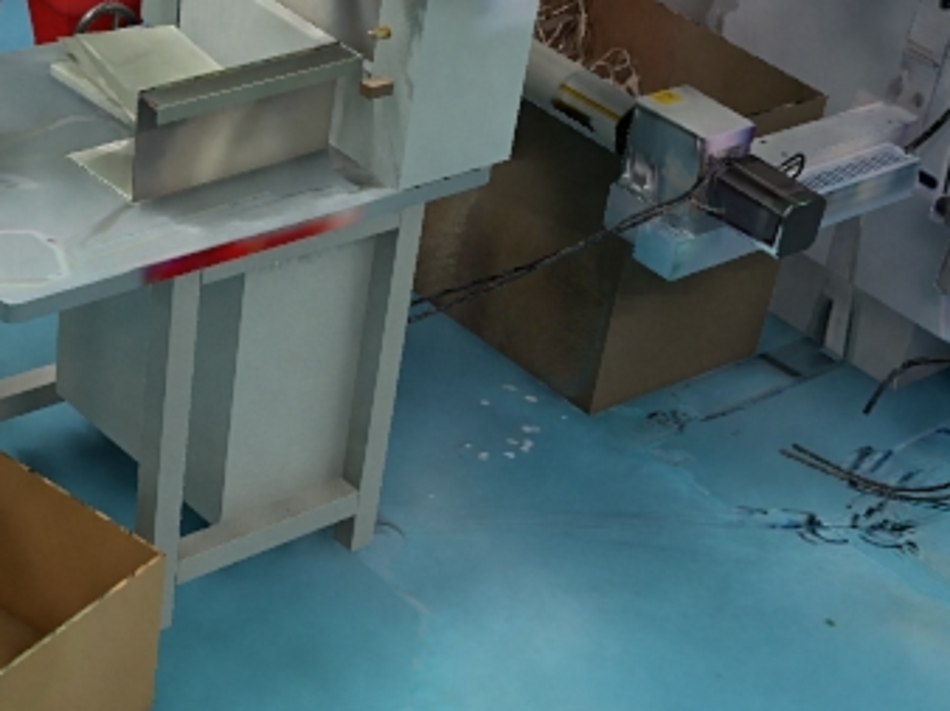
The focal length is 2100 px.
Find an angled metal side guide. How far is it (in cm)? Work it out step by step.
Pixel: (167, 125)
Opposite edges: (78, 162), (334, 89)
Size in the image = sqrt((334 - 78)**2 + (162 - 89)**2) = 266 px
Physical size ~ 31.4 cm
Distance from the camera = focal length * physical size / size in the image = 2100 * 31.4 / 266 = 247.9 cm
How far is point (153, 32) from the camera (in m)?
2.610
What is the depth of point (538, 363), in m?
3.287
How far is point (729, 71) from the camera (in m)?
3.305
